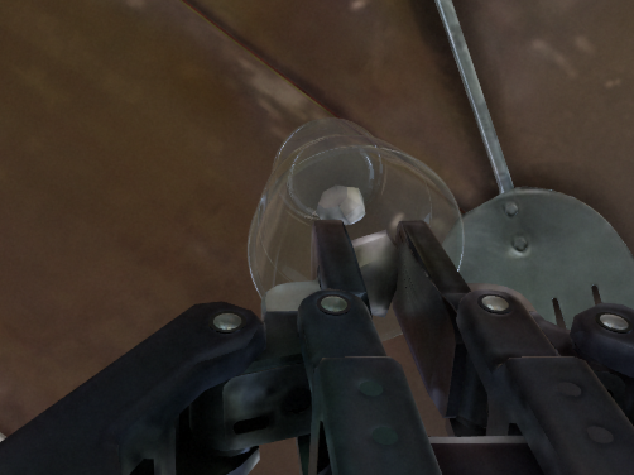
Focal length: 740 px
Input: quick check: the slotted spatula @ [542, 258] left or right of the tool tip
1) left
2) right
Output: 2
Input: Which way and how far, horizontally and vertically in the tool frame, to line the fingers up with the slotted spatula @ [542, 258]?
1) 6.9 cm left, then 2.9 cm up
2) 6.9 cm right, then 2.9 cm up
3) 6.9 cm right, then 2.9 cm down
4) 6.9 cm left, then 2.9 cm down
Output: 3
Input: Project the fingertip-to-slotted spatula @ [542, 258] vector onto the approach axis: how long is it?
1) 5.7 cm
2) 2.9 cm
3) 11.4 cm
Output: 1
